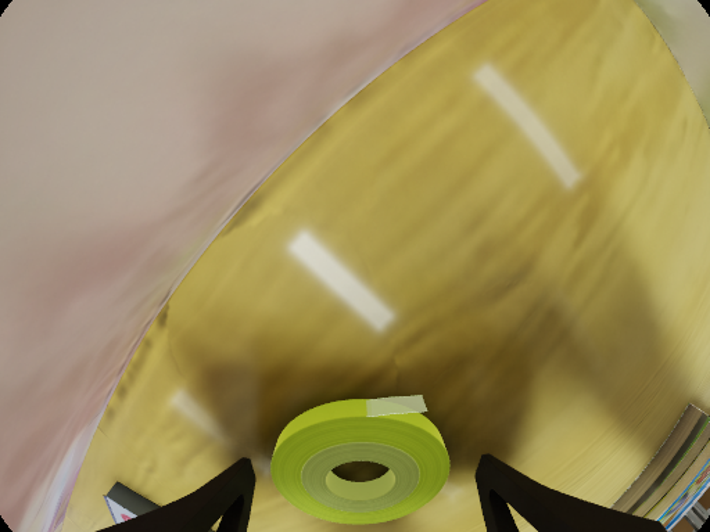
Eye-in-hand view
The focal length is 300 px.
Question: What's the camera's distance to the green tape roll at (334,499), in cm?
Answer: Around 9.4 cm.

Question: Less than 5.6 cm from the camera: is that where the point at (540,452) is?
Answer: No.

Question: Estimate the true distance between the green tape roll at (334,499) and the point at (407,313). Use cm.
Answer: Around 8.2 cm.

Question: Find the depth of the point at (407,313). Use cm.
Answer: Around 9.1 cm.

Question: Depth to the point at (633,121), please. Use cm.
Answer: Around 7.8 cm.

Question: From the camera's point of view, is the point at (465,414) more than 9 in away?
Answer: No.

